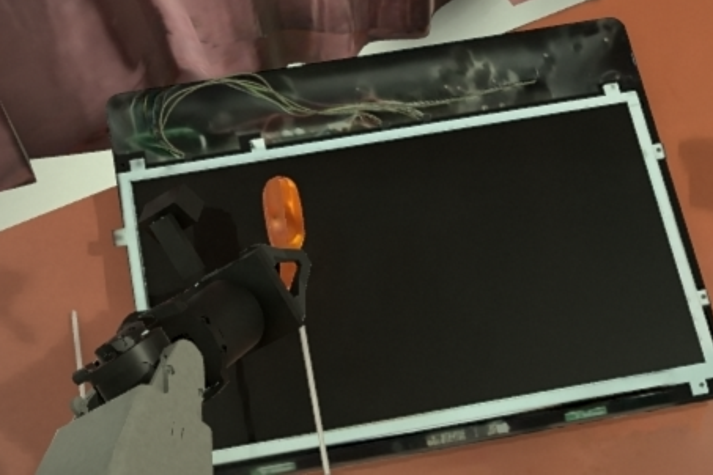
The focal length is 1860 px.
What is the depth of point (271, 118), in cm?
164.3
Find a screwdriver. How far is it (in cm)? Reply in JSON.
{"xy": [279, 227], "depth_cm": 148.0}
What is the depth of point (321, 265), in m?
1.566
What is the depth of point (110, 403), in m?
1.240
